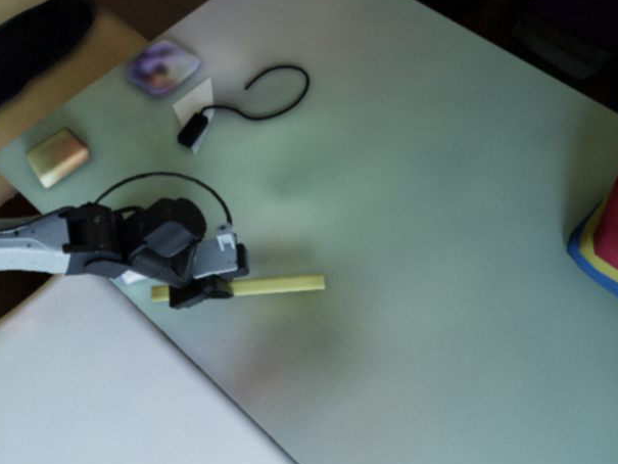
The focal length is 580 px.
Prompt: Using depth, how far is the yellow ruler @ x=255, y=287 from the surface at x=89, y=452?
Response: 337 millimetres.

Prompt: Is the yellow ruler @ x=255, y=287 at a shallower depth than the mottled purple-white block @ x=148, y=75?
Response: Yes.

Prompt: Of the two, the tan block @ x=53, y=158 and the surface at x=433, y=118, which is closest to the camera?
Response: The tan block @ x=53, y=158.

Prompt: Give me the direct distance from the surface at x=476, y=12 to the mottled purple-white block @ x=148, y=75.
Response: 1346 millimetres.

